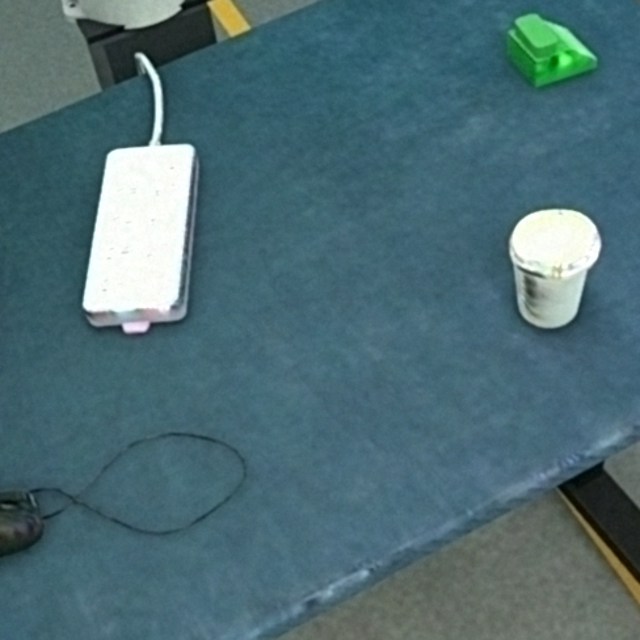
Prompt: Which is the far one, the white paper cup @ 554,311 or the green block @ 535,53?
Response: The green block.

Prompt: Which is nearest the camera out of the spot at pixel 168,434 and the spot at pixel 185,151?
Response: The spot at pixel 168,434.

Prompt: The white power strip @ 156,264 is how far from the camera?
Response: ~1.22 meters.

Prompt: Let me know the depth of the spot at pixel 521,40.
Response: ~1.37 meters.

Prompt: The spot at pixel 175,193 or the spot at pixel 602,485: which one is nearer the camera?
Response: The spot at pixel 175,193.

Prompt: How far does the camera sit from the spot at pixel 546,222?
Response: ~1.10 meters.

